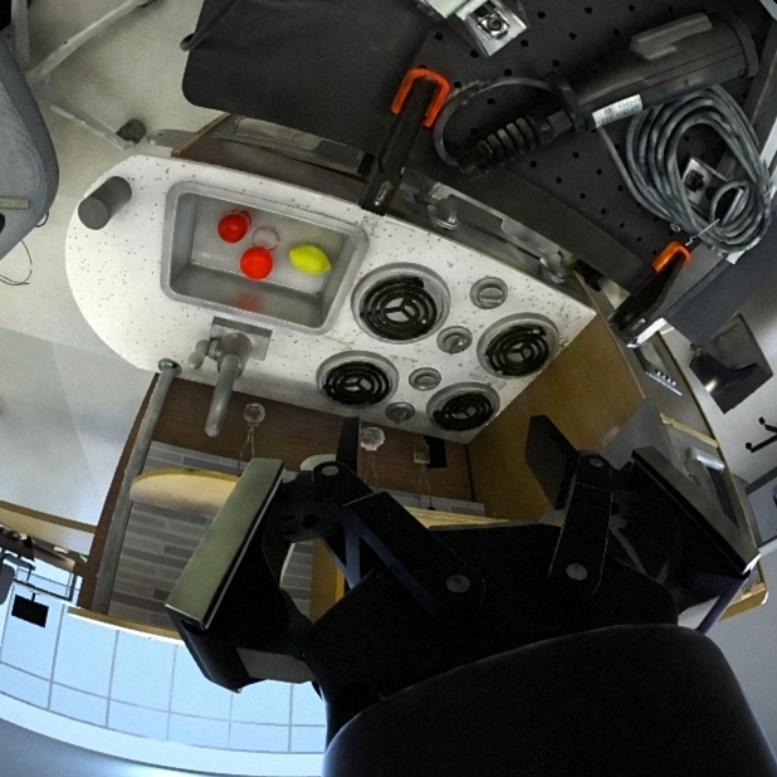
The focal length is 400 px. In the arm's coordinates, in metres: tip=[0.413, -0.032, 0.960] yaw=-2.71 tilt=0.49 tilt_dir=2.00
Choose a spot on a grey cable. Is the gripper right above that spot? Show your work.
Grey cable: pixel (751, 233)
Where the gripper would land: (379, 93)
Error right in the image ≈ 0.275 m
Error up in the image ≈ 0.061 m (as if seen from straight overhead; perspective puts the point's pixel below the landing spot)
Image right, in the arm's axes = (cos(yaw), sin(yaw)) = (cos(-2.71), sin(-2.71)) = (-0.908, -0.418)
Image up, in the arm's axes = (-sin(yaw), cos(yaw)) = (0.418, -0.908)
Move = error right · image right + error up · image up = 0.275 · (-0.908, -0.418) + 0.061 · (0.418, -0.908) = (-0.224, -0.170) m
New position = tip + move = (0.413, -0.032) + (-0.224, -0.170) = (0.189, -0.202) m
Distance to move = √((-0.224)² + (-0.170)²) = 0.281 m
Lined up (within 0.02 m)? 0.281 ≥ 0.02, so no
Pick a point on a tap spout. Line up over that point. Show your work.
Tap spout: pixel (223, 394)
Where the gripper would land: (379, 93)
Error right in the image ≈ -0.194 m
Error up in the image ≈ -0.176 m
Image right, in the arm's axes = (cos(yaw), sin(yaw)) = (cos(-2.71), sin(-2.71)) = (-0.908, -0.418)
Image up, in the arm's axes = (-sin(yaw), cos(yaw)) = (0.418, -0.908)
Move = error right · image right + error up · image up = -0.194 · (-0.908, -0.418) + (-0.176) · (0.418, -0.908) = (0.103, 0.241) m
New position = tip + move = (0.413, -0.032) + (0.103, 0.241) = (0.516, 0.209) m
Distance to move = √(0.103² + 0.241²) = 0.262 m
Lined up already (within 0.02 m)? 0.262 ≥ 0.02, so no
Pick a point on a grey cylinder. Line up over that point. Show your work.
Grey cylinder: pixel (115, 195)
Where the gripper would land: (379, 93)
Error right in the image ≈ -0.316 m
Error up in the image ≈ 0.018 m (as if seen from straight overhead; perspective puts the point's pixel below the landing spot)
Image right, in the arm's axes = (cos(yaw), sin(yaw)) = (cos(-2.71), sin(-2.71)) = (-0.908, -0.418)
Image up, in the arm's axes = (-sin(yaw), cos(yaw)) = (0.418, -0.908)
Move = error right · image right + error up · image up = -0.316 · (-0.908, -0.418) + 0.018 · (0.418, -0.908) = (0.294, 0.116) m
New position = tip + move = (0.413, -0.032) + (0.294, 0.116) = (0.707, 0.084) m
Distance to move = √(0.294² + 0.116²) = 0.316 m
Lined up already (within 0.02 m)? 0.316 ≥ 0.02, so no
